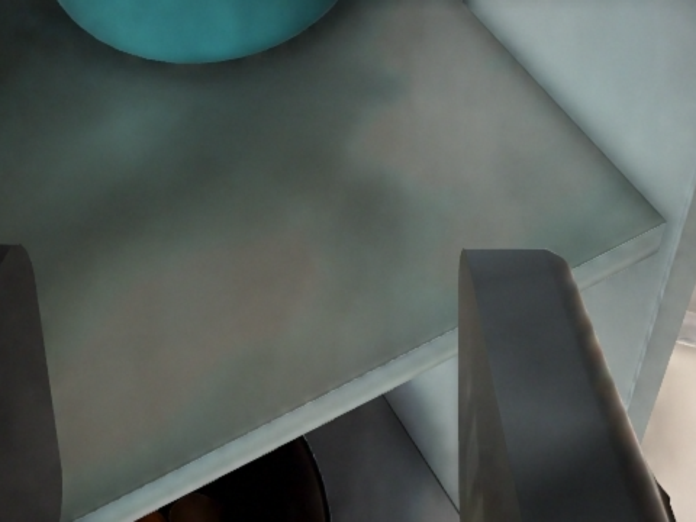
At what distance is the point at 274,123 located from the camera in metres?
0.209

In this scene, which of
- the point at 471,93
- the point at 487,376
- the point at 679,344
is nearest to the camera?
the point at 487,376

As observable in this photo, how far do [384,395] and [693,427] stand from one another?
0.463ft

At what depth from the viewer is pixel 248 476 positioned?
1.347ft

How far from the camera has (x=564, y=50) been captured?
19.7cm

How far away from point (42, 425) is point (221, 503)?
1.137 feet

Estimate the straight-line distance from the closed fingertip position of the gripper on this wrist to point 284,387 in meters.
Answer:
0.103

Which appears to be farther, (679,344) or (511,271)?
(679,344)

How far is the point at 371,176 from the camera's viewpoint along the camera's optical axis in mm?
200

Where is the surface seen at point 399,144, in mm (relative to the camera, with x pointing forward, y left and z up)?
(204, -9, 21)

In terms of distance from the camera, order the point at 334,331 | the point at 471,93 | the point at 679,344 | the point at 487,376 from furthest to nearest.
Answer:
the point at 679,344, the point at 471,93, the point at 334,331, the point at 487,376

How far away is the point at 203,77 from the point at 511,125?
0.061 m

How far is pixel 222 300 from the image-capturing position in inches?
7.31

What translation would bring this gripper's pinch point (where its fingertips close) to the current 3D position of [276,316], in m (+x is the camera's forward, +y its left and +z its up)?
(0.110, 0.005, -0.002)

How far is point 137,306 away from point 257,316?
0.021 meters

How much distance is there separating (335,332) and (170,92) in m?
0.065

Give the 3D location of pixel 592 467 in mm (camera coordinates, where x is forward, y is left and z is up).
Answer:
(47, -10, -9)

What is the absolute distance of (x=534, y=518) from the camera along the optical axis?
4.4cm

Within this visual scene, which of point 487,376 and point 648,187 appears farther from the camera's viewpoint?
point 648,187

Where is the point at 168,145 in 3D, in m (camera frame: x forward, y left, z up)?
(0.207, 0.033, 0.021)

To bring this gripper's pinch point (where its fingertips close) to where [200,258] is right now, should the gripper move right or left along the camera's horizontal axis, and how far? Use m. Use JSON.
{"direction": "left", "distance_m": 0.019}

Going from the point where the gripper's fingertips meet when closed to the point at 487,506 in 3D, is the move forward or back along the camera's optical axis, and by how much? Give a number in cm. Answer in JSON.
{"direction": "back", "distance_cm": 1.7}

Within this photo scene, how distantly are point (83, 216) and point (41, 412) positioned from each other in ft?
0.430

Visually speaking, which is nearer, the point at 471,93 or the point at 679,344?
the point at 471,93

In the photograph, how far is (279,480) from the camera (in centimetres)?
39.7

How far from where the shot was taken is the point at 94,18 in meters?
0.207

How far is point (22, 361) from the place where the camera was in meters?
0.067
